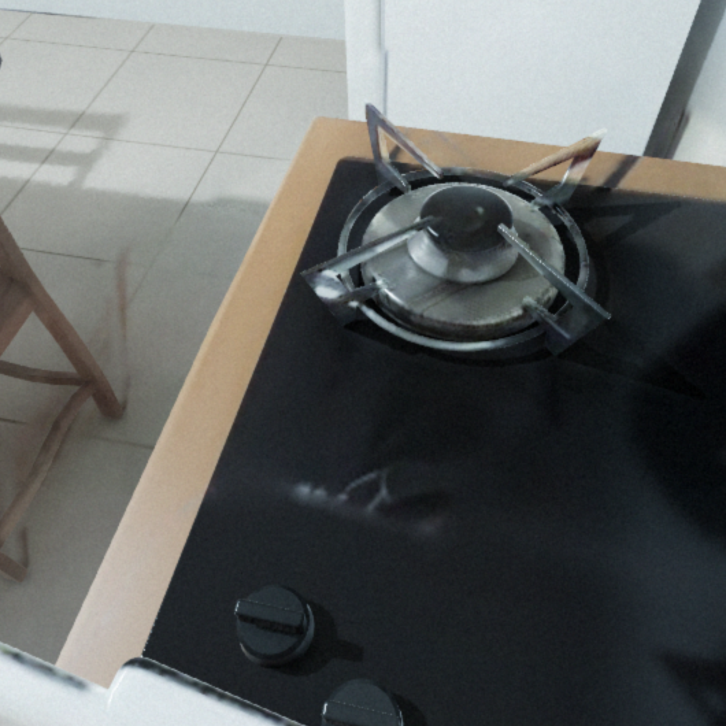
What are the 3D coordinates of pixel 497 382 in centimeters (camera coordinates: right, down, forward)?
(6.9, 1.0, 33.7)

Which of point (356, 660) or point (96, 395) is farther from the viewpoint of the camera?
point (96, 395)

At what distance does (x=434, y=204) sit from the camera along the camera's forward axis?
0.360m

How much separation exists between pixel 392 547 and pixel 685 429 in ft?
0.508

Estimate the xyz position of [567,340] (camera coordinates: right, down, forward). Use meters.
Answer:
(0.103, -0.011, 0.328)

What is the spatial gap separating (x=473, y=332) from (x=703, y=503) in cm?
13.4

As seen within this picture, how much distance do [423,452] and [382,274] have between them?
105mm

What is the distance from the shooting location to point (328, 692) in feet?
0.831

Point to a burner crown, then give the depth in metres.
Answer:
[503,259], 0.356 metres

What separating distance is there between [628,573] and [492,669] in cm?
7.2

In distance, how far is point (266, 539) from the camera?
0.954 feet

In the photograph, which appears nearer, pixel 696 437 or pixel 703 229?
pixel 696 437

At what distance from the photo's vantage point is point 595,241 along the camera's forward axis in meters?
0.396

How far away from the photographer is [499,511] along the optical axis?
0.969 ft

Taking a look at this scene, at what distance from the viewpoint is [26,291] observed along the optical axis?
1105 millimetres

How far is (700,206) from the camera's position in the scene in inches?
16.23

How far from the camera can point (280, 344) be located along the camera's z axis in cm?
35.5

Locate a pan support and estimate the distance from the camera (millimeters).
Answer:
(580,304), 307 millimeters
